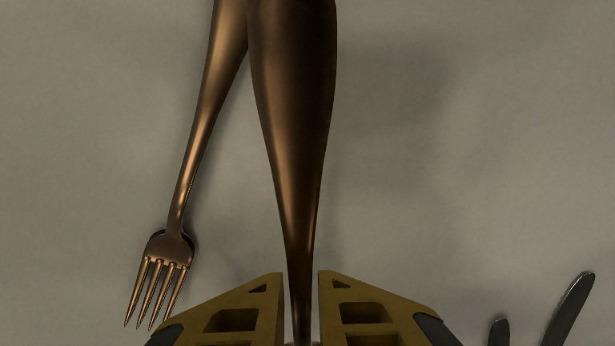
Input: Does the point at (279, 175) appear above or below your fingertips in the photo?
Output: Above
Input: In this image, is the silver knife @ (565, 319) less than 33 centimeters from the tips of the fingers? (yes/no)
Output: Yes
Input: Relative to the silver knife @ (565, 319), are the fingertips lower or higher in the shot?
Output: Higher
